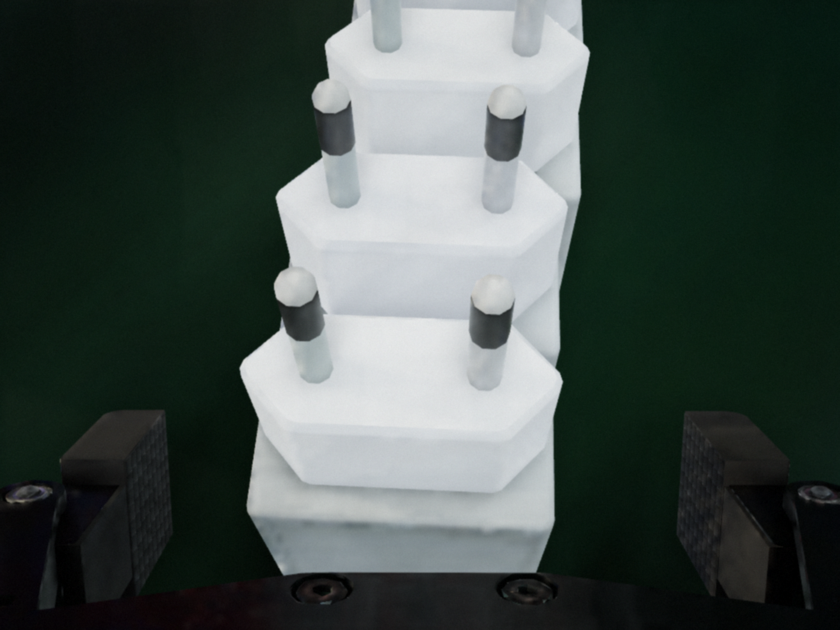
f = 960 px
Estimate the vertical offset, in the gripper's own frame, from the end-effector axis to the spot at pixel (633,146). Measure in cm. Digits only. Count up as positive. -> 3.9
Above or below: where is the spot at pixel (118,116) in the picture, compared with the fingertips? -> Above
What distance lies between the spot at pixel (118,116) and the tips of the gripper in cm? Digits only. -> 12.2
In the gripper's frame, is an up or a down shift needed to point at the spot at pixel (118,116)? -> up
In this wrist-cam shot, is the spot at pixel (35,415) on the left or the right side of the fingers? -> left
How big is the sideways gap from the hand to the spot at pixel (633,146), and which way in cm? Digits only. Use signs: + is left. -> -4.4
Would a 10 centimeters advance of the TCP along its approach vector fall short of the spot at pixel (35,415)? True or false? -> False
